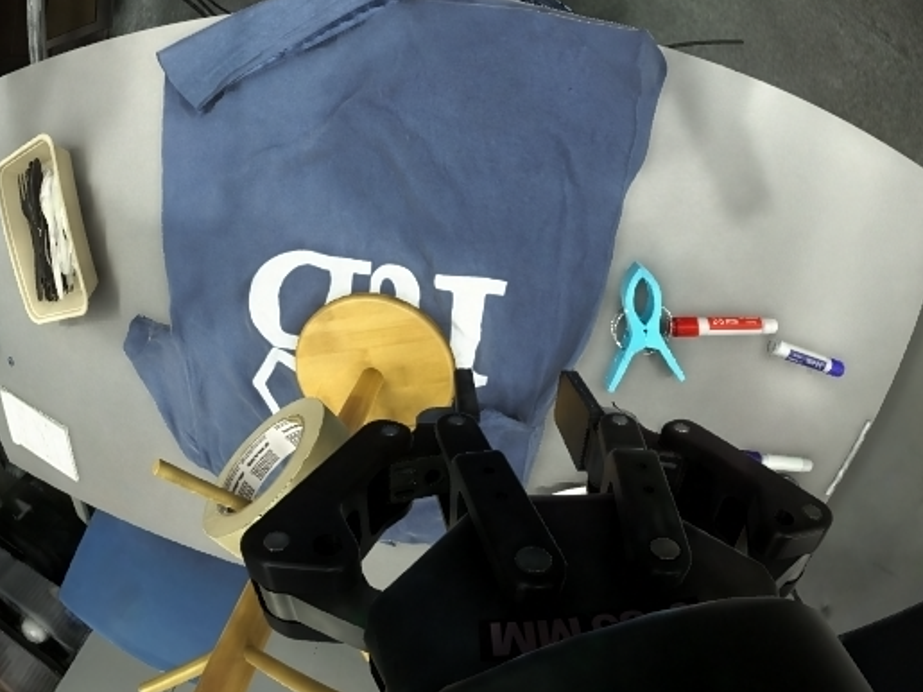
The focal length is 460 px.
### If the end effector travels 0.45 metres straight along where it's pointed, does it stop short of the blue clip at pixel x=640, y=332?
A. Yes
B. No
B

### By how much should the gripper move forward to bring its tips level with point x=613, y=54?
A. 0.35 metres
B. 0.13 metres
C. 0.08 metres
D. 0.21 metres
D

### In which direction and by how much should the end effector translate sideways to align with the blue clip?
A. 0.15 metres right
B. 0.15 metres left
A

### In the gripper's own coordinates, how far up or down is point x=613, y=54 from its approach axis?
A. 0.19 metres up
B. 0.19 metres down
A

